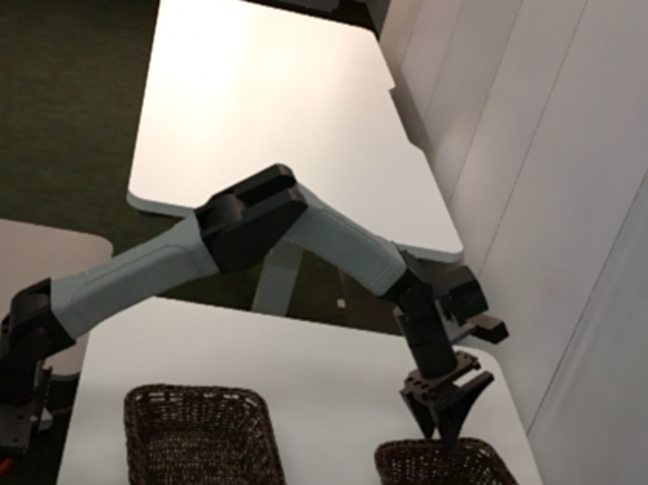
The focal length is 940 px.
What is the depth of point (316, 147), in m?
2.232
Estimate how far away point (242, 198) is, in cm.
114.5
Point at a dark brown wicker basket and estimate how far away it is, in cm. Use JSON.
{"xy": [136, 420], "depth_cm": 124.6}
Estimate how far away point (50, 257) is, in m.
2.057
